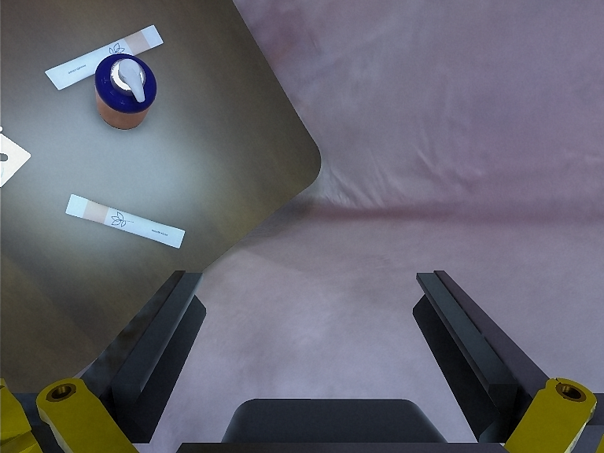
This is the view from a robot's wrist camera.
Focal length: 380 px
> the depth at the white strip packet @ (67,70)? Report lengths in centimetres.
Close to 45.6 cm.
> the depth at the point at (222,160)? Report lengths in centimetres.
Close to 55.9 cm.
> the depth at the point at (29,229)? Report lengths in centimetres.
Close to 45.8 cm.
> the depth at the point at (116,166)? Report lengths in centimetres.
Close to 49.4 cm.
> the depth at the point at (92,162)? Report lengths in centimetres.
Close to 48.1 cm.
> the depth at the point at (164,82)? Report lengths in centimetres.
Close to 51.2 cm.
